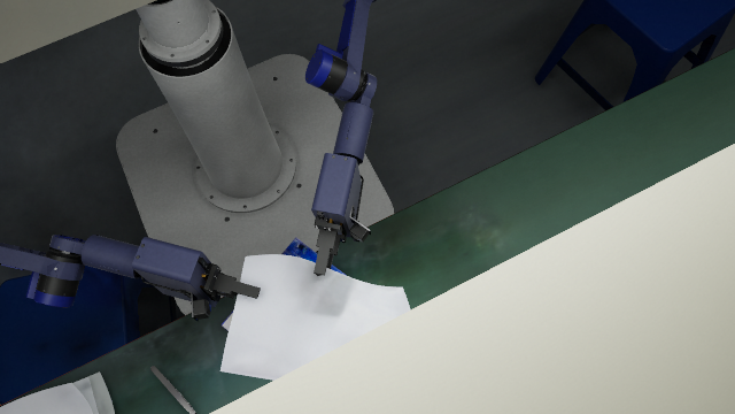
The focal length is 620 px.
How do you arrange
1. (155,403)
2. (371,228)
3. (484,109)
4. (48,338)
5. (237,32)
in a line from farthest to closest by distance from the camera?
(237,32), (484,109), (48,338), (371,228), (155,403)

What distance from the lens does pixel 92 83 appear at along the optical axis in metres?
2.010

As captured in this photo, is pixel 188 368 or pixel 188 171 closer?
pixel 188 368

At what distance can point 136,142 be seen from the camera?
1.565 metres

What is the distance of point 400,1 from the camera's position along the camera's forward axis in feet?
6.883

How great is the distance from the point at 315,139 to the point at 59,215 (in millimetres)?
850

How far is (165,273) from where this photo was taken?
32.48 inches

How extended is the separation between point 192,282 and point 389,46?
1.385 m

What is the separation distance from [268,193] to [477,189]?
57.4cm

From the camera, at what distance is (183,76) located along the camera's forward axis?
1.054m

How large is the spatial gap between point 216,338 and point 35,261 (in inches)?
11.71

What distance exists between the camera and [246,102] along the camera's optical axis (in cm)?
120.2

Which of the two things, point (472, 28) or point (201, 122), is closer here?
point (201, 122)

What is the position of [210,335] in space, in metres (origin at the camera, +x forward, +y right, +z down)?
(1.028, -0.258, 0.211)

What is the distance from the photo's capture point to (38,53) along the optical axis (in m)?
2.060

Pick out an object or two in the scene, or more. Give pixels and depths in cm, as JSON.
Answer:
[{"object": "white sheet", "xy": [85, 386], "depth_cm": 99.2}, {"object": "metal tweezers", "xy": [185, 401], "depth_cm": 98.1}]

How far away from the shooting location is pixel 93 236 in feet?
2.975

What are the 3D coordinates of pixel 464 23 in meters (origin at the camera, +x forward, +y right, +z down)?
(2.057, 0.320, -0.603)
